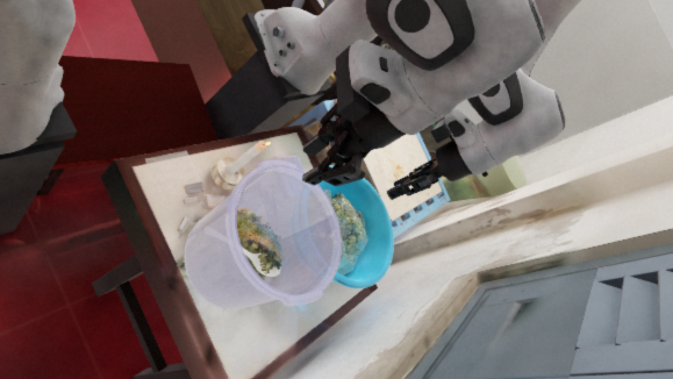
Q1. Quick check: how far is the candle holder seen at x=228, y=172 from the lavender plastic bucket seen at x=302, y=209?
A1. about 15.4 centimeters

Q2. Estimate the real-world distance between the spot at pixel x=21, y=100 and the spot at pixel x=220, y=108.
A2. about 65.3 centimeters

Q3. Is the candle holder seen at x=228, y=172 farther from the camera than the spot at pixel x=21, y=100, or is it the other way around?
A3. the candle holder seen at x=228, y=172

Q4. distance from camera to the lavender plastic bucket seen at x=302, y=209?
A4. about 68.4 centimeters

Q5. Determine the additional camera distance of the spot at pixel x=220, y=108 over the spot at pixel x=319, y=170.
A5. about 53.2 centimeters

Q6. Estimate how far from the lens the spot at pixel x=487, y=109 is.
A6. about 69.5 centimeters

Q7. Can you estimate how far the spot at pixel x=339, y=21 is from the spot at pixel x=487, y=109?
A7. about 34.6 centimeters

